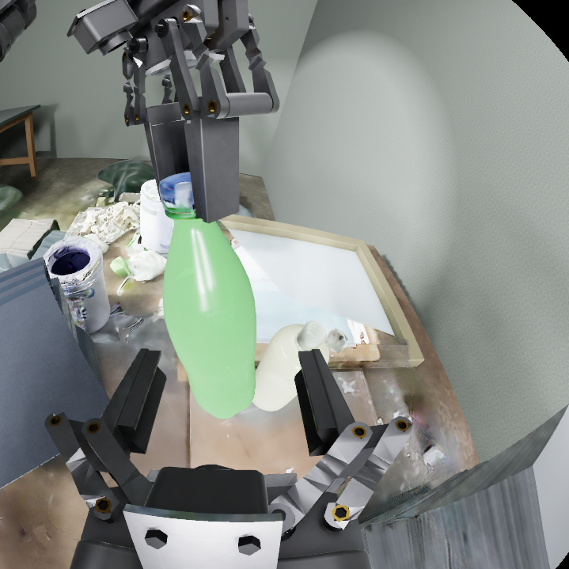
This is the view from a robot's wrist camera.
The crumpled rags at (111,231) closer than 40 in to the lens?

yes

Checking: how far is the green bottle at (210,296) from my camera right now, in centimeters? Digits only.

17.3

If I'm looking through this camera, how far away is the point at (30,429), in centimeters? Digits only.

11.6

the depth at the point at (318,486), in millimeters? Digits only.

75

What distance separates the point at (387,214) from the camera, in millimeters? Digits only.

1126

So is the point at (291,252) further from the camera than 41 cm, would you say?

yes

